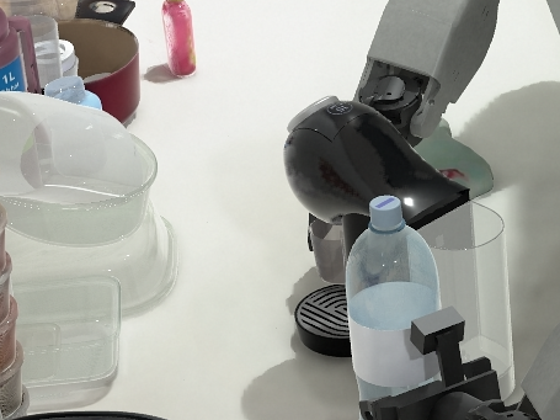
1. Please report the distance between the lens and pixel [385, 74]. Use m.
around 3.23 m
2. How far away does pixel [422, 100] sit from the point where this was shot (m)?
around 3.16 m
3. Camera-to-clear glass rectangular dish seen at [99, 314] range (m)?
around 3.08 m
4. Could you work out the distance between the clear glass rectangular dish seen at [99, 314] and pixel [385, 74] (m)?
around 0.42 m
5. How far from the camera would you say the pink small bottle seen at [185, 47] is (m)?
around 3.55 m
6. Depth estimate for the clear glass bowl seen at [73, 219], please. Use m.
around 3.08 m
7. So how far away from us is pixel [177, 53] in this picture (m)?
around 3.55 m
